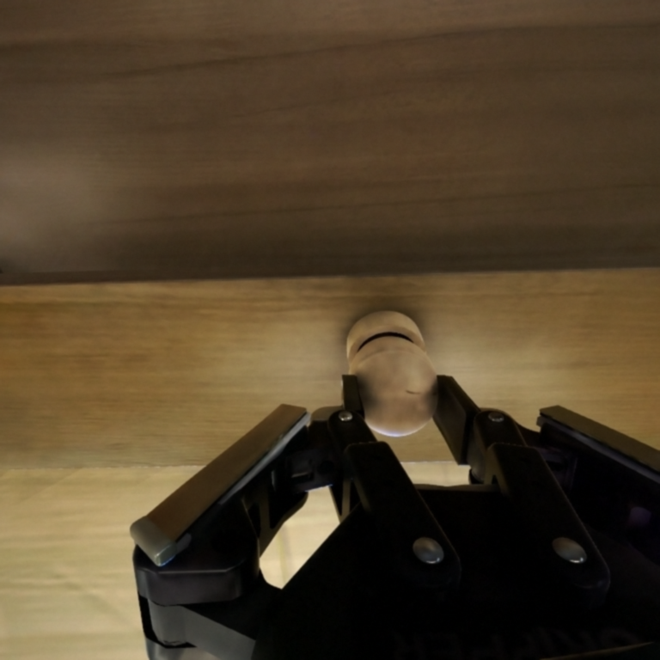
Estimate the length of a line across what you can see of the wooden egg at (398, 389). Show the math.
Physical size ≈ 4.5 cm
Endpoints: (380, 337), (413, 432)
Size in pixels = √((413 − 380)² + (432 − 337)²) = 101 px
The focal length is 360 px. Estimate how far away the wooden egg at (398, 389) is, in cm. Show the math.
Depth = focal length × physical size / size in pixels = 360 × 4.5 / 101 = 16.0 cm
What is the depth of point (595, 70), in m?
0.244
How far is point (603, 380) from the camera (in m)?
0.218
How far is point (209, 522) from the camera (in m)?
0.075
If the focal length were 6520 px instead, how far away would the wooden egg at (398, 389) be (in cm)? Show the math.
Depth = focal length × physical size / size in pixels = 6520 × 4.5 / 101 = 290.5 cm
